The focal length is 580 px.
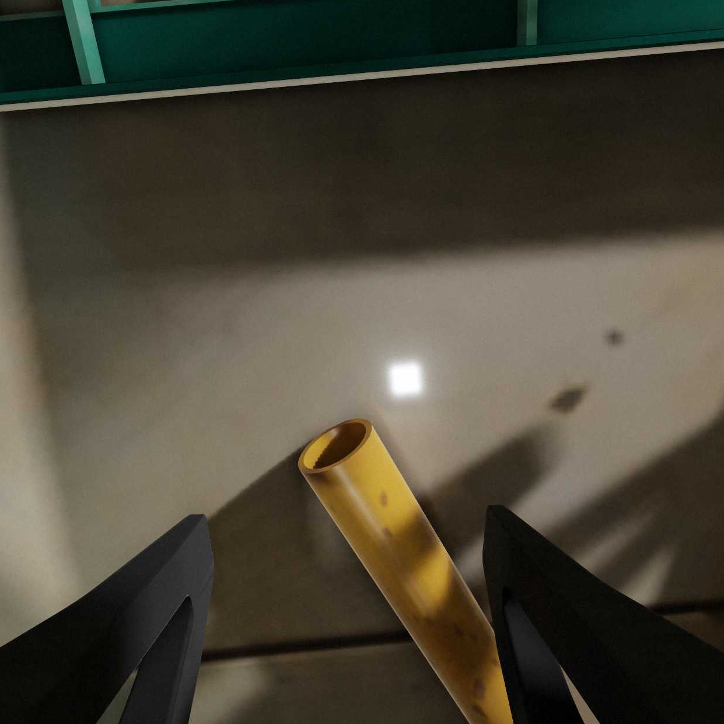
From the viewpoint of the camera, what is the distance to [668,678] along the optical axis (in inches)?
2.21

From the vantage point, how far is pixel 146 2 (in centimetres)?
10.7

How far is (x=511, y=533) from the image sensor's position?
94 mm

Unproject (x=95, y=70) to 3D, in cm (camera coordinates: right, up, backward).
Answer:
(-4.9, 5.3, -10.8)

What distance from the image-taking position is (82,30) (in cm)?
10.4

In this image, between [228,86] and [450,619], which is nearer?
[228,86]

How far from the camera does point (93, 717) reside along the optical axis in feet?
0.21

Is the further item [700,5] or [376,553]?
[376,553]

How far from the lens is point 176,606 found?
91mm

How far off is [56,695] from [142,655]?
2.1 centimetres

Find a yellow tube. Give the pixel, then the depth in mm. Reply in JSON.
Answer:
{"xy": [350, 495], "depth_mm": 129}

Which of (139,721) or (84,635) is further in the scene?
(139,721)

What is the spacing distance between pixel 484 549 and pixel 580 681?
44 mm

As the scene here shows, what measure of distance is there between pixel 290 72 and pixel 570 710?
0.11 metres

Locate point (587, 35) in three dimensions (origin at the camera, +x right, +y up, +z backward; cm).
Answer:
(4.3, 6.2, -11.1)

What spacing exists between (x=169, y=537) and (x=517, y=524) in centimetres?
5.8

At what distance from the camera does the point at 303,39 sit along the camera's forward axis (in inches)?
4.34

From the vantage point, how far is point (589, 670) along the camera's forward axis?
6.6 centimetres
